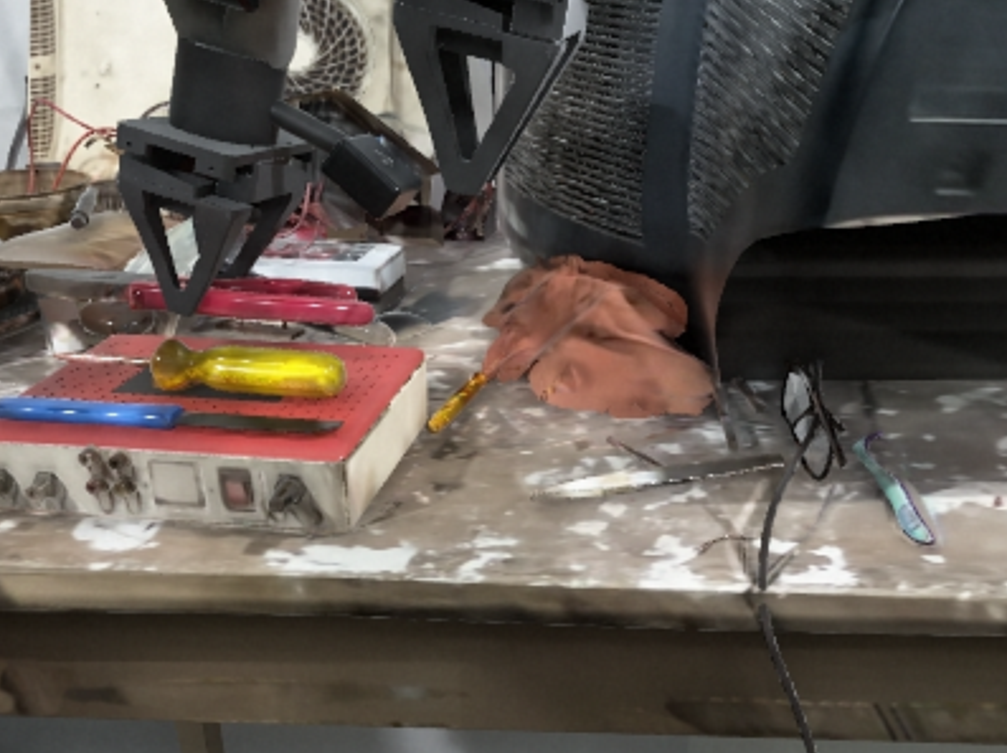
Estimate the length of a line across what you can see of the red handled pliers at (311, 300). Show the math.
True size ≈ 9.5 cm
Edges: (205, 295), (370, 304)
Size in the image = sqrt((370 - 205)^2 + (304 - 295)^2) = 165 px
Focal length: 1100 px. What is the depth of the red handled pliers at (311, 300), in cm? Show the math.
Distance from the camera = focal length * true size / size in the image = 1100 * 9.5 / 165 = 63.3 cm
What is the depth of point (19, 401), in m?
0.568
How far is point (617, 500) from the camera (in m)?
0.596
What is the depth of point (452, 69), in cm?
48.6
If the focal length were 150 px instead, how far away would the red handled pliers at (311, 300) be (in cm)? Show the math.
Distance from the camera = focal length * true size / size in the image = 150 * 9.5 / 165 = 8.6 cm
